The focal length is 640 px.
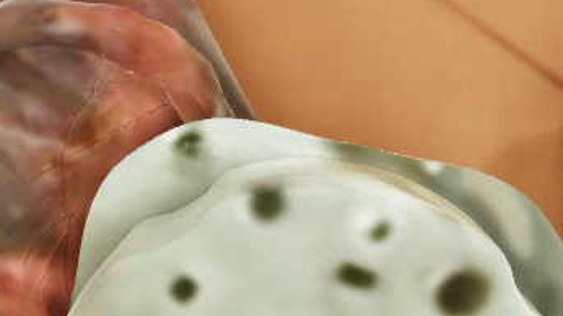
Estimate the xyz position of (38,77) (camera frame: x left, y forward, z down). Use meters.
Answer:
(0.046, 0.122, -0.015)

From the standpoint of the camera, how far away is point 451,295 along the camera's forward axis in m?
0.088

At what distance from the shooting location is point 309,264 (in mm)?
87

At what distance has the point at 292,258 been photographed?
0.087 meters

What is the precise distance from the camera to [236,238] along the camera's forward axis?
0.285 feet

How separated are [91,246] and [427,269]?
0.184 feet

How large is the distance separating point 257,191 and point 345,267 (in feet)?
0.052

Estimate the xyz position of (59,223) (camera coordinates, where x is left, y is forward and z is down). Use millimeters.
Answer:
(42, 123, 12)

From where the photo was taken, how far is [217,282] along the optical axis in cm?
8.8

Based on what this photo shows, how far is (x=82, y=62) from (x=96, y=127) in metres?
0.013

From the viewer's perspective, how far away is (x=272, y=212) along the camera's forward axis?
8.7 cm

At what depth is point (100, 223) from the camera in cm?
10.9

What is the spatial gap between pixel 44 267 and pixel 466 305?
0.079 m

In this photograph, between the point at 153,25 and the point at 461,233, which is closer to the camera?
the point at 461,233

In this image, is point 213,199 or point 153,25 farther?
point 153,25

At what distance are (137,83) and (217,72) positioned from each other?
16 mm

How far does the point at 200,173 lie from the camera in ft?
0.354

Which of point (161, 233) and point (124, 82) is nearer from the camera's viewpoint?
point (161, 233)

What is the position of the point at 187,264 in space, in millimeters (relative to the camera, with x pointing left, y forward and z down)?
(13, 87, 14)

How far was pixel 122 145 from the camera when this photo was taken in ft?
0.406
